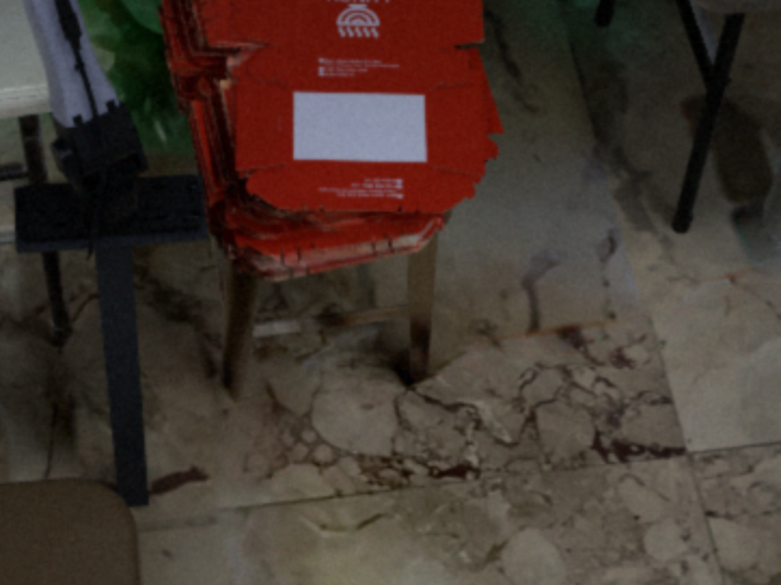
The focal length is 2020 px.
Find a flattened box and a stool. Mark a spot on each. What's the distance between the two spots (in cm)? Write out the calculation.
Flattened box: pixel (363, 102), depth ≈ 251.3 cm
Stool: pixel (234, 378), depth ≈ 288.7 cm
Gap in the image plane ≈ 40.2 cm
Depth gap = 288.7 - 251.3 = 37.4 cm
Straight-line distance = sqrt(gap in the image plane^2 + depth gap^2) = sqrt(40.2^2 + 37.4^2) = 54.9 cm
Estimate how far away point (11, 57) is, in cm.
235.9
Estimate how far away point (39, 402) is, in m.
2.935
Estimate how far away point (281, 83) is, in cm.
253.1
